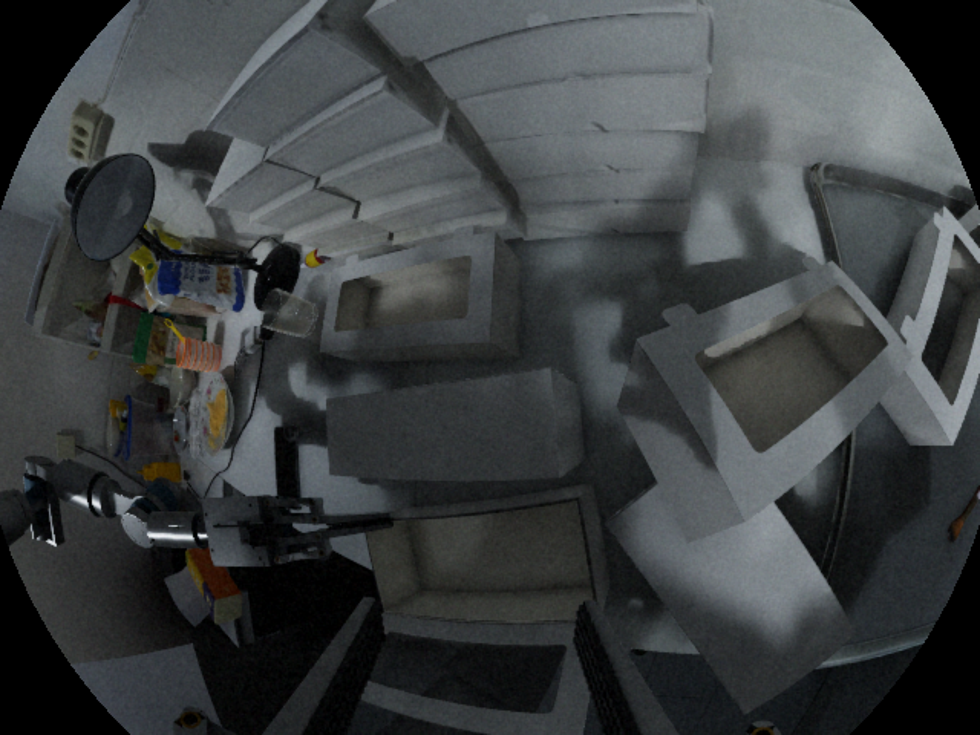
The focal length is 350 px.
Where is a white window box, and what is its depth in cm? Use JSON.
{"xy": [427, 317], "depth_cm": 37.7}
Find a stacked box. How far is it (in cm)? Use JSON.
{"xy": [683, 114], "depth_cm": 19.1}
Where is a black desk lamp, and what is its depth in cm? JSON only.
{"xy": [117, 218], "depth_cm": 29.4}
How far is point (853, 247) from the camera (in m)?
0.246
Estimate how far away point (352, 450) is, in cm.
34.0
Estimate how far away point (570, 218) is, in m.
0.367
